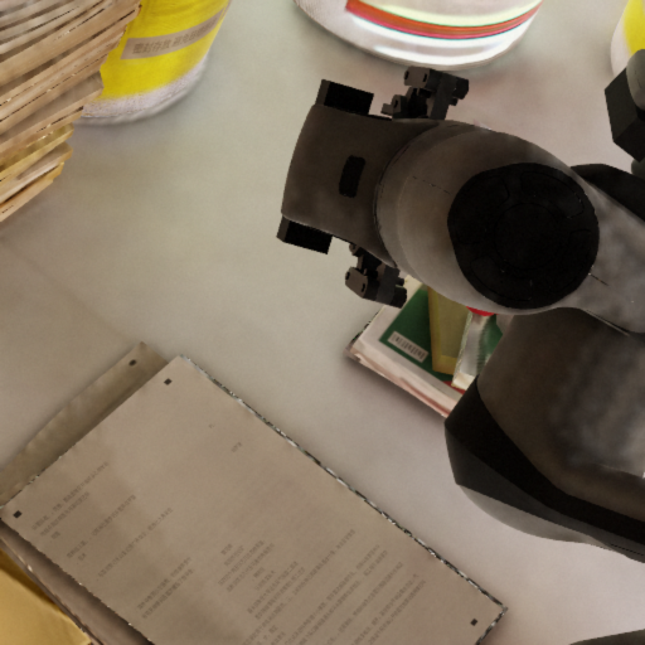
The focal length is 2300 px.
Figure out whether the printed sheet near (180,479) or point (513,386) is nearer the camera.
a: point (513,386)
b: the printed sheet near (180,479)
-> a
Distance between the printed sheet near (180,479) and point (513,386) please
a: 0.26 m
b: 1.84 m
c: 0.50 m
d: 0.96 m
-> c
For this image, determine the depth of point (279,505).
a: 0.92 m
b: 2.83 m
c: 1.61 m
-> c
